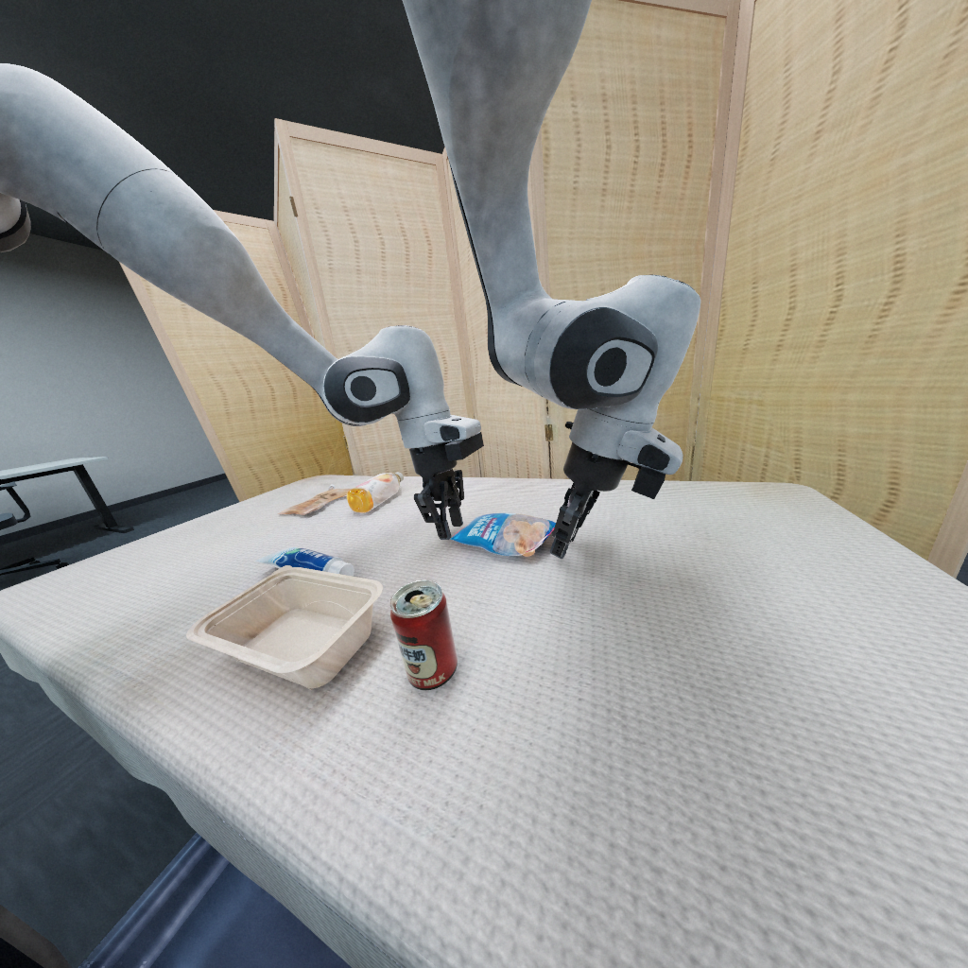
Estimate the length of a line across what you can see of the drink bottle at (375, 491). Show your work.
Actual size ≈ 15.9 cm
Edge pixels: (348, 506), (399, 478)
Apparent size = √((399 - 348)² + (506 - 478)²) = 58 px
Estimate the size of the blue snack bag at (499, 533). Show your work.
Actual size ≈ 15.6 cm
Edge pixels: (456, 532), (548, 536)
Apparent size = √((548 - 456)² + (536 - 532)²) = 92 px
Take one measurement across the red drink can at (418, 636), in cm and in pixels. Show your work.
Actual size ≈ 5.0 cm
Edge pixels: (397, 642), (451, 628)
Apparent size = √((451 - 397)² + (642 - 628)²) = 56 px
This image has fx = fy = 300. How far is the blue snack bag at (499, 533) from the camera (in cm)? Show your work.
Distance from the camera = focal length · actual size / apparent size = 300 · 15.6 / 92 = 50.9 cm
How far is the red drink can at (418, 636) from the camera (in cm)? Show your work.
Distance from the camera = focal length · actual size / apparent size = 300 · 5.0 / 56 = 26.8 cm
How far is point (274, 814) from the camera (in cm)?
20.9
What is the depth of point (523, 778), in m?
0.211
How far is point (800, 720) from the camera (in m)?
0.224
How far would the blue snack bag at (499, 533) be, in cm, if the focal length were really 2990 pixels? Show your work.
Distance from the camera = focal length · actual size / apparent size = 2990 · 15.6 / 92 = 507.0 cm
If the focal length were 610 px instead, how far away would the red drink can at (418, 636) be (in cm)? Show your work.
Distance from the camera = focal length · actual size / apparent size = 610 · 5.0 / 56 = 54.5 cm
